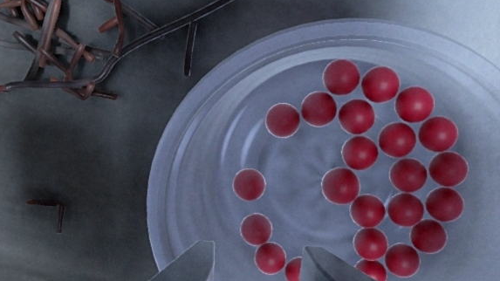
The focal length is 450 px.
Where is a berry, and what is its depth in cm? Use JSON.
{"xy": [251, 188], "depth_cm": 17.1}
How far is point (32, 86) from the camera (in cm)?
17.0
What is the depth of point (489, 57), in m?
0.160
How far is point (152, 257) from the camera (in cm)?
20.6
